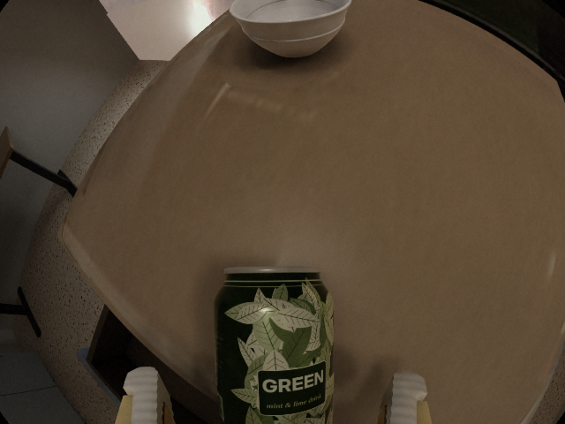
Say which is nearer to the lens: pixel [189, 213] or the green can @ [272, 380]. the green can @ [272, 380]
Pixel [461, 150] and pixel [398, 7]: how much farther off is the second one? 3.0 inches
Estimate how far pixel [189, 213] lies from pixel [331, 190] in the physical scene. 4.5 inches
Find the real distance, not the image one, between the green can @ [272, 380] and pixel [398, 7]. 18.2 inches
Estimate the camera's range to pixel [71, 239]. 8.0 inches
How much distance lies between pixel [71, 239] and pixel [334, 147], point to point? 12.0 inches
